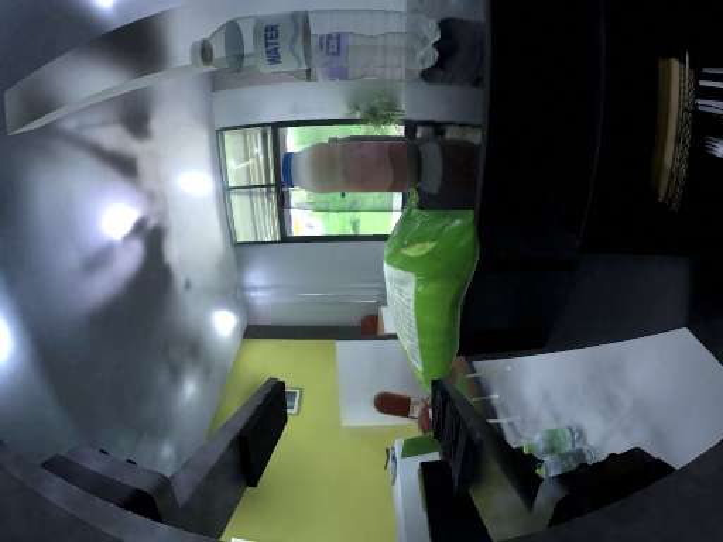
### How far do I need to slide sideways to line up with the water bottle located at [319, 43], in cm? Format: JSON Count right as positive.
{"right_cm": -4}

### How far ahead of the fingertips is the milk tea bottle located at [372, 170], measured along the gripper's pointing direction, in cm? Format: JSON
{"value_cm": 23}

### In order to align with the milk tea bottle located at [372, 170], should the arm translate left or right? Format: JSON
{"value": "right"}

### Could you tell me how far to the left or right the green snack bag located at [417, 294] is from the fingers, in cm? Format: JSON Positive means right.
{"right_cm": 3}

